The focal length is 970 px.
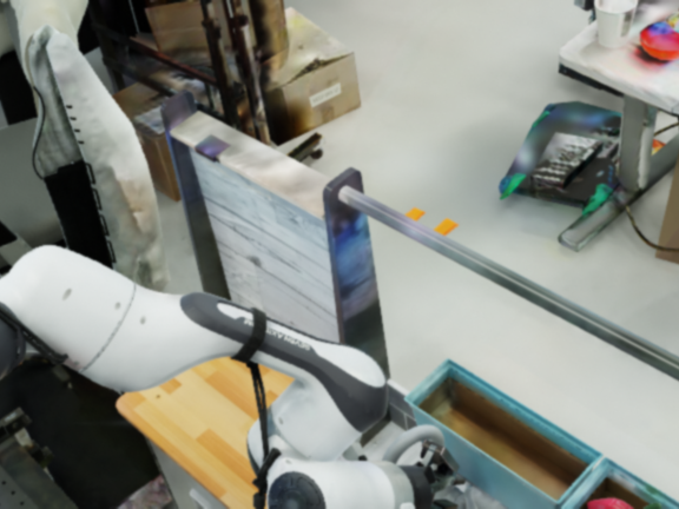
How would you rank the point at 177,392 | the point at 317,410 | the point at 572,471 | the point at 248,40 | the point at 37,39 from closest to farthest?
the point at 317,410 → the point at 572,471 → the point at 177,392 → the point at 37,39 → the point at 248,40

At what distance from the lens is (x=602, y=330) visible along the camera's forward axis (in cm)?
98.4

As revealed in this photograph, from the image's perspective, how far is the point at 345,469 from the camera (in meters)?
1.045

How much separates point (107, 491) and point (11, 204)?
0.704 meters

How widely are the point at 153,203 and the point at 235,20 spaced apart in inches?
26.83

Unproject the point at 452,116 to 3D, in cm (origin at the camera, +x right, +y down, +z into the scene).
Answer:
(36.0, -44.3, 310.7)

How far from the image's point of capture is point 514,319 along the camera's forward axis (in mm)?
2441

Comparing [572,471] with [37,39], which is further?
[37,39]

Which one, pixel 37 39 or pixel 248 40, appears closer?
pixel 37 39

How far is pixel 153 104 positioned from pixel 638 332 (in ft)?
5.120

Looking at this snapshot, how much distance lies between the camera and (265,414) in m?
1.059

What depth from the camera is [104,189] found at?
6.526 ft

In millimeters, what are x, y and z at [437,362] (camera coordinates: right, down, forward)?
(240, 263, 2372)

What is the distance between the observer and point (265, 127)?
2770 mm

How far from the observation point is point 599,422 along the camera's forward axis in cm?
218.7

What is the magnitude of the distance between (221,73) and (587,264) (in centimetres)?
108.7

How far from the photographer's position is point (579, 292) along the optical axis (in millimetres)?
2481
